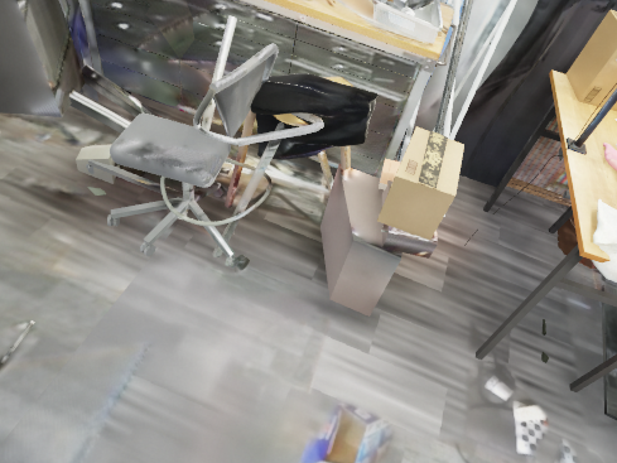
For the point at <364, 10> versus the cardboard box seen at <423, 164>, the deeper object is the point at <364, 10>.
Between the point at <265, 310> and the pink cloth seen at <611, 159>, the nearer to the camera turns out to be the pink cloth seen at <611, 159>.
Seen from the camera, the point at <321, 276> lies at a depth of 7.4 feet.
As for the point at <399, 452> and the point at <463, 169>, the farther away is the point at <463, 169>.
By my estimate, the point at <285, 389> is 6.1 feet from the camera.
By my estimate, the point at <324, 405> is 6.1 feet from the camera.
